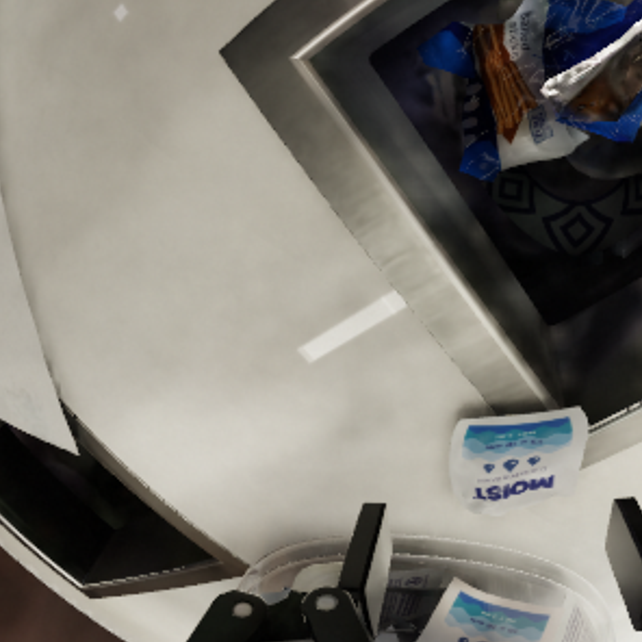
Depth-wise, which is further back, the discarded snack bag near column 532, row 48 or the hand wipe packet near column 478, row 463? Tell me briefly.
The discarded snack bag, by depth.
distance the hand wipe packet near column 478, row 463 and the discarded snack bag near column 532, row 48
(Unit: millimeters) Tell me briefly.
Around 218 mm.
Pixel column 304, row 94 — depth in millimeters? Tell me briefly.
Roughly 122 mm from the viewpoint.
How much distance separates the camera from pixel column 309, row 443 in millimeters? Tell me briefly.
Roughly 191 mm.
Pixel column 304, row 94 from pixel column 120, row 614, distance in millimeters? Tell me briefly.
Straight line: 508 mm.
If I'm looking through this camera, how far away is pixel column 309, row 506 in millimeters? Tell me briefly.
215 mm or so.
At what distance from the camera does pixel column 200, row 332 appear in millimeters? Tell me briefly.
It's roughly 177 mm from the lens.
